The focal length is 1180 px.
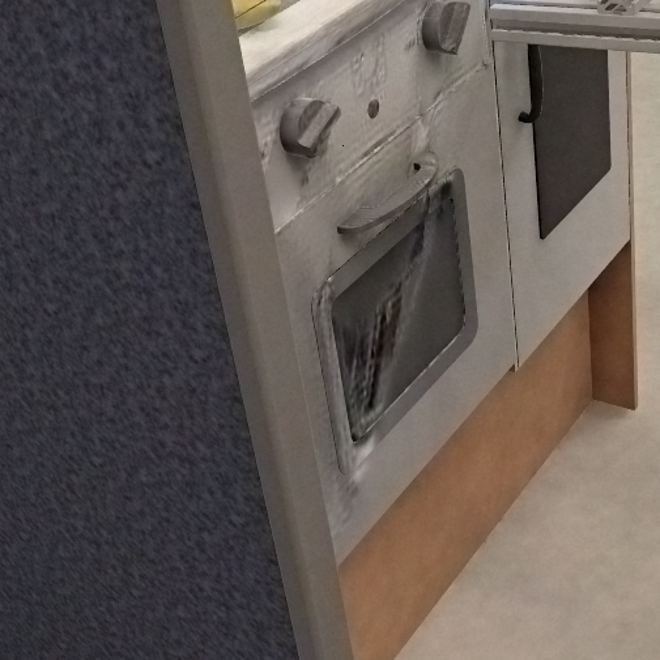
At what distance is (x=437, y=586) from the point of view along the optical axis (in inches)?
49.03

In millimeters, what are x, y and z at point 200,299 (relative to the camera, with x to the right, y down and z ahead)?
(-60, -14, 547)

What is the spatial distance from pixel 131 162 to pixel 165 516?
0.23 m

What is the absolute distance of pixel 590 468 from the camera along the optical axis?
1394 mm

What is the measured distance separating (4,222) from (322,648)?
0.932 ft

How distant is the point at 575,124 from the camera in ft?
3.76

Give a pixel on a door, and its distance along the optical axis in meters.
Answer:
(570,107), 1.129 meters

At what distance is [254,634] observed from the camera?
0.68 metres

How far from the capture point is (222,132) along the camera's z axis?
48.4cm

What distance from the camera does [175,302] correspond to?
0.56 meters

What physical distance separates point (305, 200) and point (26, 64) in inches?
12.21

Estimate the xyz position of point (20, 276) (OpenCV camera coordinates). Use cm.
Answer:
(-16.8, -2.9, 62.9)

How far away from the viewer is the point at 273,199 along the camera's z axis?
781 millimetres

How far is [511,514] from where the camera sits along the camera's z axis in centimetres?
134.8

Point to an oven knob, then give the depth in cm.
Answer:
(302, 119), 76.2 cm

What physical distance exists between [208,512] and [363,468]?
0.33 meters
